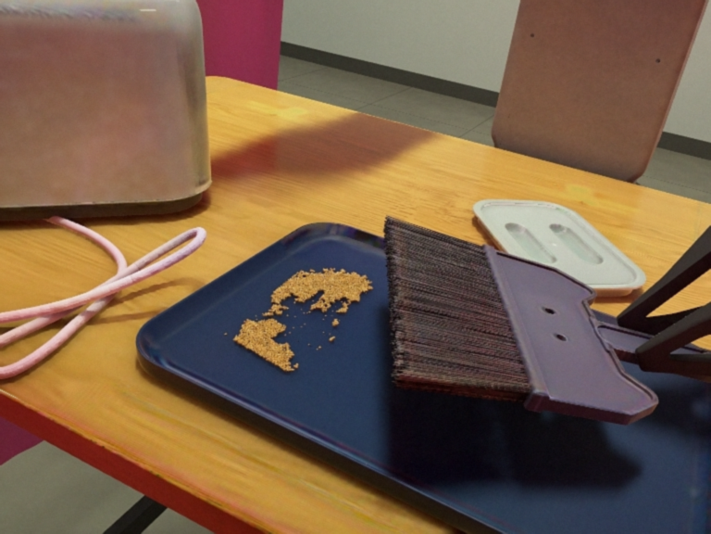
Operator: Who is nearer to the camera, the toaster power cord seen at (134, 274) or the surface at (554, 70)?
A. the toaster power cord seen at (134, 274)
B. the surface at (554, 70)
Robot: A
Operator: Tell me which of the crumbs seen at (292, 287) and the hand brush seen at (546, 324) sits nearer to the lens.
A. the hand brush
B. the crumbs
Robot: A
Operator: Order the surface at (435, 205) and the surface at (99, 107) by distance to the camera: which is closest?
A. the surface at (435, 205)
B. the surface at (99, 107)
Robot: B
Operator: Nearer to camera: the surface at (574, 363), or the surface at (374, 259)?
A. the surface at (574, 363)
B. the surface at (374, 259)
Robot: A
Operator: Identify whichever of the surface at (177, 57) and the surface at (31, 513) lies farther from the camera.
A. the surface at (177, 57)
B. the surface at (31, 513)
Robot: B
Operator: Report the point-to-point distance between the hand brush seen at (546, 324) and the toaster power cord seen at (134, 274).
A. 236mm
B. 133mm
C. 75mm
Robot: A
